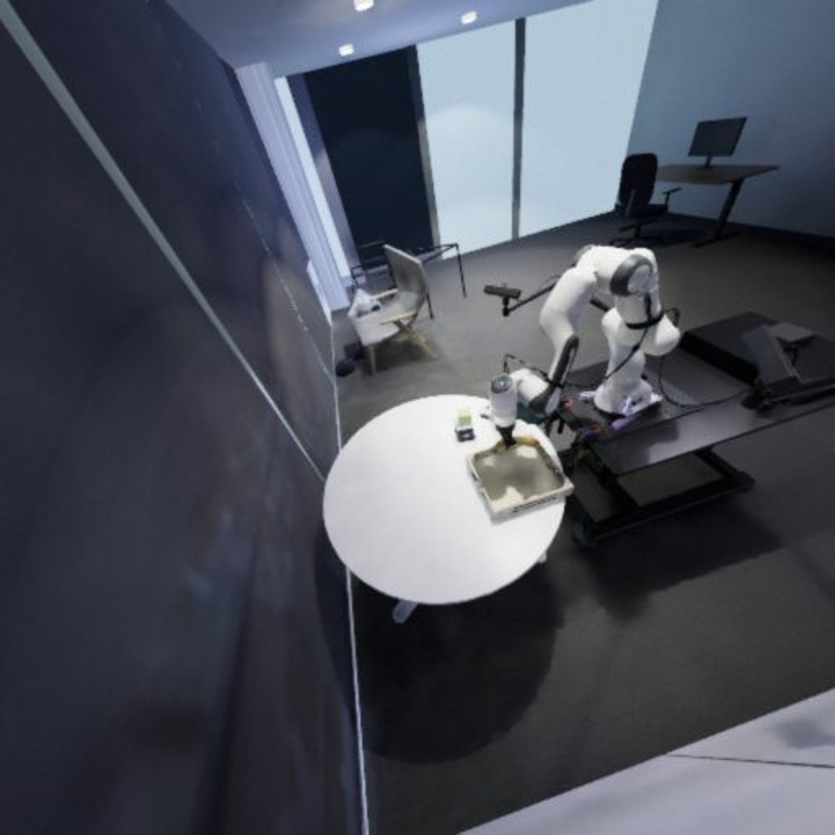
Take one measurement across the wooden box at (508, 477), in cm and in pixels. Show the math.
Real size ≈ 31.3 cm
Edges: (479, 488), (554, 462)
Apparent size = sqrt((554 - 479)^2 + (488 - 462)^2) = 79 px
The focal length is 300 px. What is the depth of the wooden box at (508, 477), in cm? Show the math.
Depth = focal length * real size / apparent size = 300 * 31.3 / 79 = 118.9 cm
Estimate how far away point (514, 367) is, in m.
2.920
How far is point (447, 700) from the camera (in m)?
1.321
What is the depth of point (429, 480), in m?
1.270
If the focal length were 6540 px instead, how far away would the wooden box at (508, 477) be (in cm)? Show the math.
Depth = focal length * real size / apparent size = 6540 * 31.3 / 79 = 2591.2 cm
